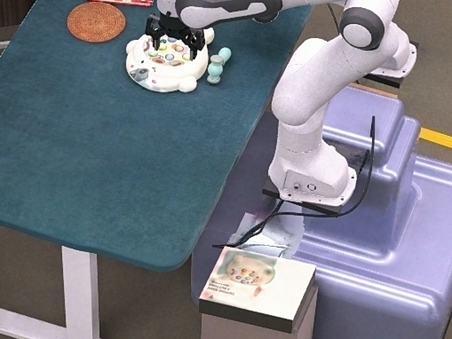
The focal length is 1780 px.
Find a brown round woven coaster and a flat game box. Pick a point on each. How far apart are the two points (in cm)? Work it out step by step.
Brown round woven coaster: at (104, 18), depth: about 484.7 cm
Flat game box: at (249, 283), depth: about 467.0 cm
Offset across the image: about 82.7 cm
Depth offset = 484.7 - 467.0 = 17.7 cm
Total distance = sqrt(offset across the image^2 + depth offset^2) = sqrt(82.7^2 + 17.7^2) = 84.6 cm
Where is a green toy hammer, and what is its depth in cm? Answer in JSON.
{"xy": [218, 63], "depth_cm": 468.2}
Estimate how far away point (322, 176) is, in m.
4.430
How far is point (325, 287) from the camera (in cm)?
478.7
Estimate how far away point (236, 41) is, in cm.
484.0
